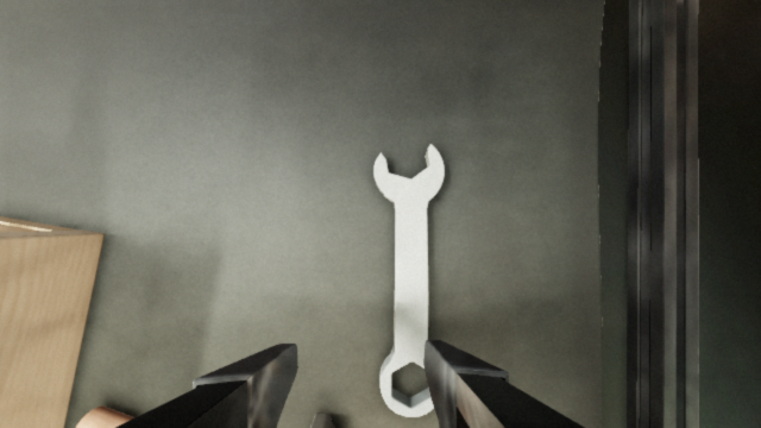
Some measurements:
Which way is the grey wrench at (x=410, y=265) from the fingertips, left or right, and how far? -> Right: 2.5 cm.
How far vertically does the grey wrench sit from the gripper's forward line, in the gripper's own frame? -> Up: 2.2 cm.
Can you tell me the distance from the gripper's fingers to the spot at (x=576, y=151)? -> 17.7 cm.
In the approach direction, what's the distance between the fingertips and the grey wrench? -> 5.6 cm.
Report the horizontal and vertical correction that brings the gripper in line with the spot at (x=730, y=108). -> Right: 23.9 cm / up: 12.4 cm.
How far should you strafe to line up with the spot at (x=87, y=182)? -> Left: 18.4 cm.
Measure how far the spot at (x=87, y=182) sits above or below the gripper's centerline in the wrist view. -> Up: 7.4 cm.
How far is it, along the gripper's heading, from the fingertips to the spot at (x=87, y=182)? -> 6.5 cm.
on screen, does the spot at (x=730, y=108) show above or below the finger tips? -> Above.
